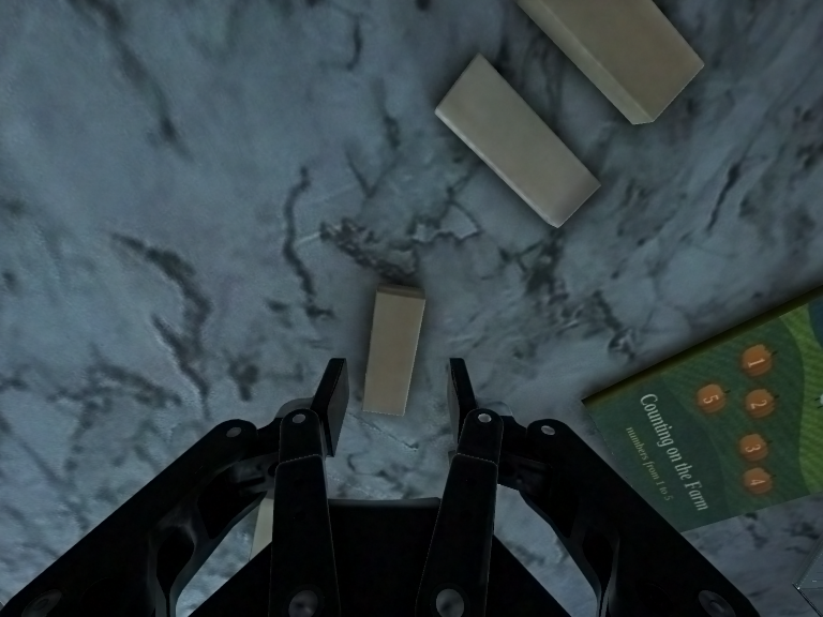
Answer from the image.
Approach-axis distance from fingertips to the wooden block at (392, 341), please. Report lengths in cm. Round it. That'd be 3 cm.
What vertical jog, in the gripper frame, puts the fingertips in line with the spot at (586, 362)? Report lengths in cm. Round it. The gripper should go 2 cm down.
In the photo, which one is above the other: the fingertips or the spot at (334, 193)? In the photo, the spot at (334, 193) is above the fingertips.
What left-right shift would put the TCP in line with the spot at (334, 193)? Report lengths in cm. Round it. Best guess: 3 cm to the left.
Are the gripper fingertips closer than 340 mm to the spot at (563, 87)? Yes.
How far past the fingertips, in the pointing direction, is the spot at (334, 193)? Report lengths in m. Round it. Approximately 0.04 m.
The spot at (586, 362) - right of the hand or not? Yes.
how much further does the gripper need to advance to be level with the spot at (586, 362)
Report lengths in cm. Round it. I'd say 4 cm.
